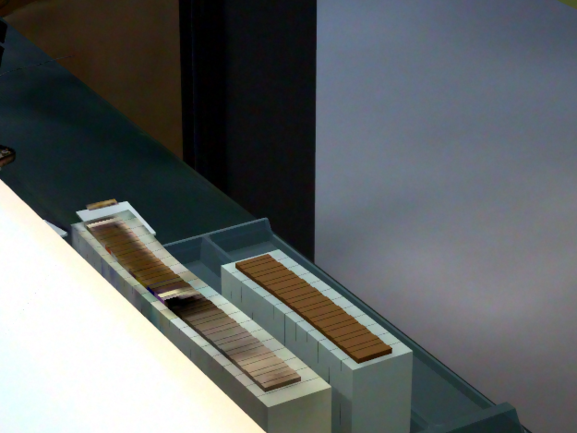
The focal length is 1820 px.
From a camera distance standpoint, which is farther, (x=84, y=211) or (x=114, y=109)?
(x=114, y=109)

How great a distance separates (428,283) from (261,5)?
1.133 meters

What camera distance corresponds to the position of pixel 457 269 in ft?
9.373

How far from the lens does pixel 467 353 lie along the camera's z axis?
2629 millimetres

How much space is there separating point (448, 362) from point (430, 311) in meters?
0.147

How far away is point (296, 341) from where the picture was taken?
43.37 inches

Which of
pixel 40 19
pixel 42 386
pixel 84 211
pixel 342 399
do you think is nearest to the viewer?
pixel 42 386

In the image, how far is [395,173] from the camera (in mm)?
3170

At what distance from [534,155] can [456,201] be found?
242mm

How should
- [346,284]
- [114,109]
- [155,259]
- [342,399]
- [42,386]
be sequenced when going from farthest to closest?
[346,284], [114,109], [155,259], [342,399], [42,386]

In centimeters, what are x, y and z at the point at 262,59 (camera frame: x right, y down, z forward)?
(-2.5, -15.3, 177.6)

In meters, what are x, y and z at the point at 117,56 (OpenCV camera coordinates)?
(-0.219, -0.205, 2.337)

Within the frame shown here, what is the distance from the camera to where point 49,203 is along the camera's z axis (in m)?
1.381

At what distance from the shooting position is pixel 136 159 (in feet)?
4.766

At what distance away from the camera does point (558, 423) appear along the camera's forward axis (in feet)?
8.088

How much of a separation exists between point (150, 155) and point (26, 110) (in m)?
0.144

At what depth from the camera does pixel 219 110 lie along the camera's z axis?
1793 mm

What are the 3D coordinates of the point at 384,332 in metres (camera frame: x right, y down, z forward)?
(0.057, 0.069, 1.086)

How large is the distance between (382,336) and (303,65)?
748 millimetres

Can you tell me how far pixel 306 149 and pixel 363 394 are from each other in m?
0.797

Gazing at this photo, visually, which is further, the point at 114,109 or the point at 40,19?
the point at 40,19

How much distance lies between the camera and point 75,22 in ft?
7.472

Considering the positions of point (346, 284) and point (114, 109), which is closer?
point (114, 109)
